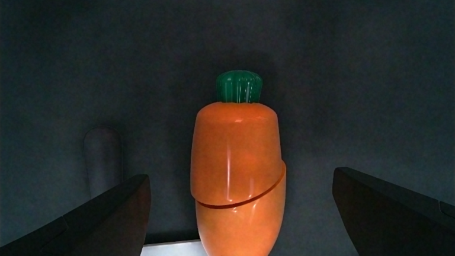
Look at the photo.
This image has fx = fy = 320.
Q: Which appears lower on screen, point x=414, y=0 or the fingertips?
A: the fingertips
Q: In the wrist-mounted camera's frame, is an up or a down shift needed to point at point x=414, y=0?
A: up
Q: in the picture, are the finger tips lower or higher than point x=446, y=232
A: higher
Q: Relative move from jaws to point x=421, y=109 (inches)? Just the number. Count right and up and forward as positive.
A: (+3, +1, +1)
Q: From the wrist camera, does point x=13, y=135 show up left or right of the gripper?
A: left
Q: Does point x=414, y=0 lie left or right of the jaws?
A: right
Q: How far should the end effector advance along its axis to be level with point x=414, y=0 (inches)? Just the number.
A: 2
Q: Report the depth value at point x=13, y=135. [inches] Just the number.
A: 5
